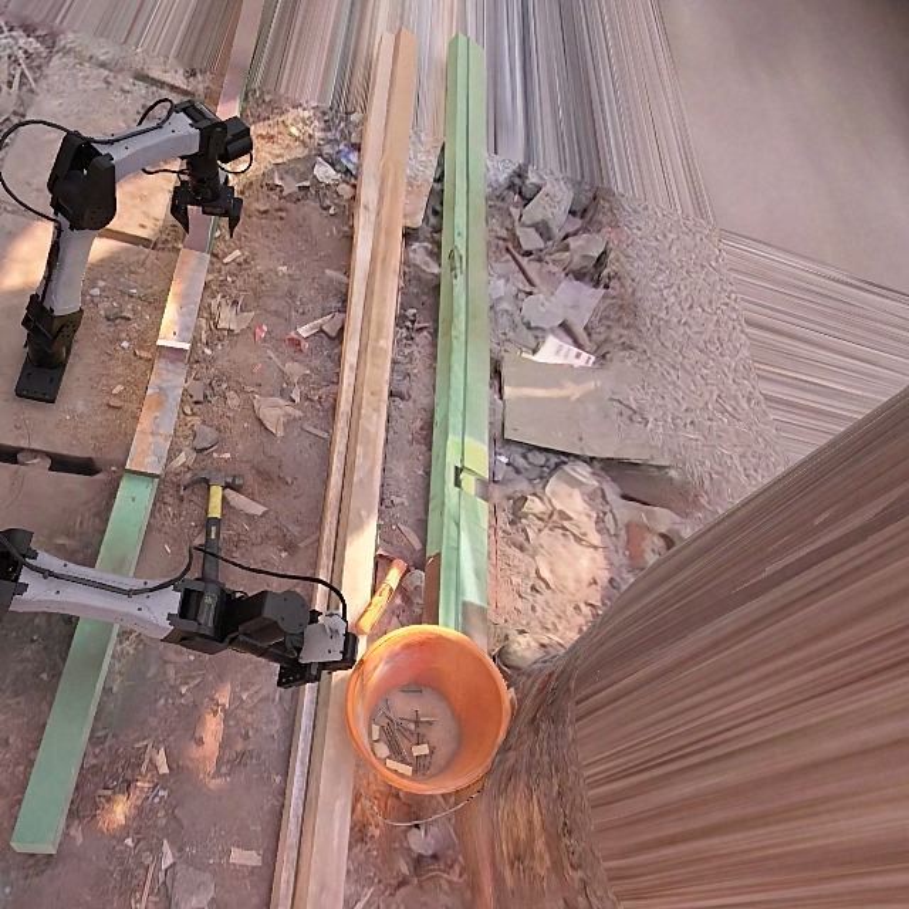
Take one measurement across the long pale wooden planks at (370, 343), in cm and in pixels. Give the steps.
Real size: about 10.5 cm
Opposite edges: (343, 341), (391, 345)
Apparent size = sqrt((391 - 343)^2 + (345 - 341)^2) = 48 px
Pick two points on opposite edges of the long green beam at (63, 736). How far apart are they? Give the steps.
Real size: about 6.4 cm
Opposite edges: (44, 731), (86, 743)
Apparent size = sqrt((86 - 44)^2 + (743 - 731)^2) = 44 px
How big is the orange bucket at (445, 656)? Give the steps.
Real size: about 25.7 cm
Opposite edges: (389, 783), (463, 635)
Apparent size = sqrt((463 - 389)^2 + (783 - 635)^2) = 165 px
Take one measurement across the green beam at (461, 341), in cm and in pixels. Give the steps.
Real size: about 12.6 cm
Opposite edges: (437, 341), (489, 342)
Apparent size = sqrt((489 - 437)^2 + (342 - 341)^2) = 52 px
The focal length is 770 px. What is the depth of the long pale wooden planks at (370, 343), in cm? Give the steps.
Depth = focal length * real size / apparent size = 770 * 10.5 / 48 = 168.4 cm
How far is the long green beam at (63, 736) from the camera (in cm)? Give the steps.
Depth = focal length * real size / apparent size = 770 * 6.4 / 44 = 112.0 cm
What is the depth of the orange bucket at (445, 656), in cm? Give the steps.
Depth = focal length * real size / apparent size = 770 * 25.7 / 165 = 119.9 cm
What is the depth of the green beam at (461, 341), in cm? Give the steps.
Depth = focal length * real size / apparent size = 770 * 12.6 / 52 = 186.6 cm
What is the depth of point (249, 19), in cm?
222.0
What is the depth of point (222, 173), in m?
1.531
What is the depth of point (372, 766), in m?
1.130
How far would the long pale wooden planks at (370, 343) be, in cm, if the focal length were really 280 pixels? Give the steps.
Depth = focal length * real size / apparent size = 280 * 10.5 / 48 = 61.2 cm
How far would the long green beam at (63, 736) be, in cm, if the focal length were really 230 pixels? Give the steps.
Depth = focal length * real size / apparent size = 230 * 6.4 / 44 = 33.5 cm
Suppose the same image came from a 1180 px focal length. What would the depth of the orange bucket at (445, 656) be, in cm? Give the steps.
Depth = focal length * real size / apparent size = 1180 * 25.7 / 165 = 183.8 cm
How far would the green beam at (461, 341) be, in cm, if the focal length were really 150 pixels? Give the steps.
Depth = focal length * real size / apparent size = 150 * 12.6 / 52 = 36.3 cm
